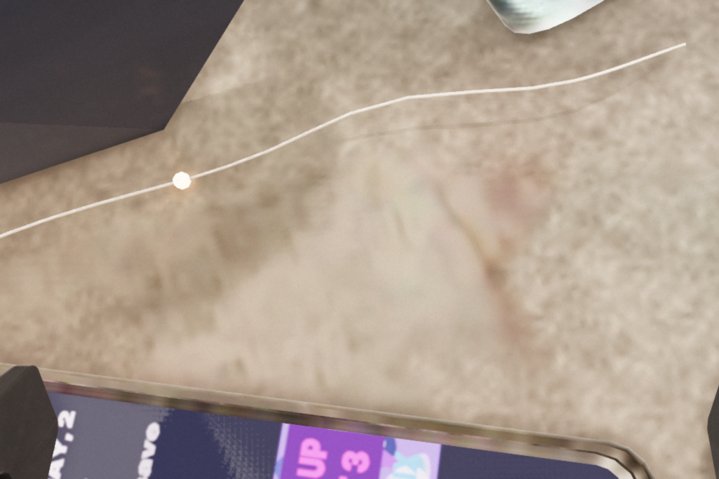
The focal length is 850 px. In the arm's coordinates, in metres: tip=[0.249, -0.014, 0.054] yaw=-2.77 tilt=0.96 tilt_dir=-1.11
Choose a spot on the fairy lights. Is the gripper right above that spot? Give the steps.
Fairy lights: pixel (183, 179)
Spot straight below the gripper: (407, 408)
Gap right in the picture: about -0.045 m
Gap up in the picture: about 0.045 m
Picture right, in the arm's axes = (cos(yaw), sin(yaw)) = (cos(-2.77), sin(-2.77)) = (-0.932, -0.363)
Picture up, in the arm's axes = (-sin(yaw), cos(yaw)) = (0.363, -0.932)
Move = gap right * picture right + gap up * picture up = -0.045 * (-0.932, -0.363) + 0.045 * (0.363, -0.932) = (0.058, -0.026) m
Target = tip + move = (0.249, -0.014) + (0.058, -0.026) = (0.307, -0.040) m
Length of the move = sqrt(0.058^2 + (-0.026)^2) = 0.064 m
Lined up (within 0.02 m)? 0.064 >= 0.02, so no
